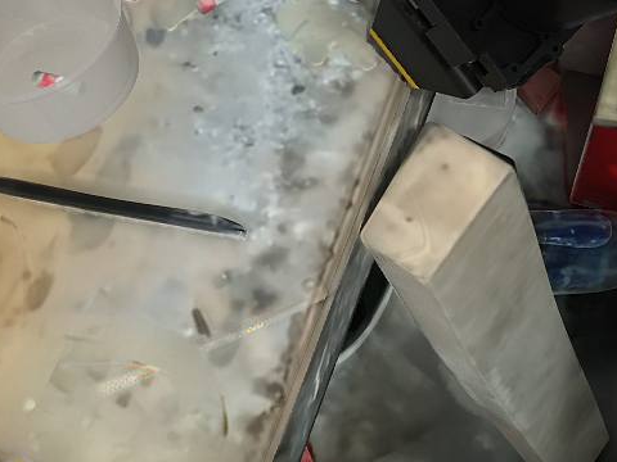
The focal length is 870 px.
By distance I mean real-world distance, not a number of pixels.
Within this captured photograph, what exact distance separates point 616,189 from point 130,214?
656 mm

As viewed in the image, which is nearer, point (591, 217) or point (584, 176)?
point (591, 217)

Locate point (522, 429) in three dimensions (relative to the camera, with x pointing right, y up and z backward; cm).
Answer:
(15.2, -14.1, -62.0)

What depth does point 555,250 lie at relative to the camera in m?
0.867

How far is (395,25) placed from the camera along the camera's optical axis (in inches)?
14.70

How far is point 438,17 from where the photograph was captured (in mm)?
327

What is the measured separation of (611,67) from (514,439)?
12.28 inches

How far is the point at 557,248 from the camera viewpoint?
2.846 ft

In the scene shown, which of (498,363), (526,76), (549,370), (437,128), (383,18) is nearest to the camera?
(526,76)

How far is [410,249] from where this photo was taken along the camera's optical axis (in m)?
0.392

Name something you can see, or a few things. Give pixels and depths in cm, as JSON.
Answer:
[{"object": "wooden block", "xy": [424, 238], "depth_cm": 39.3}, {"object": "slim black stick", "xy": [134, 207], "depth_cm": 40.3}]

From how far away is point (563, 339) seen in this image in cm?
59.9

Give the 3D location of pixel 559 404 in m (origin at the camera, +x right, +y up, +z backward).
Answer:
(0.191, -0.132, -0.664)

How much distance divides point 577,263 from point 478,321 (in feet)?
1.451

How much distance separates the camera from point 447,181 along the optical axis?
15.83 inches

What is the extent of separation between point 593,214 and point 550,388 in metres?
0.288

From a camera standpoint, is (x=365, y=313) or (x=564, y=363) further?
(x=365, y=313)

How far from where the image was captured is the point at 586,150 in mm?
879
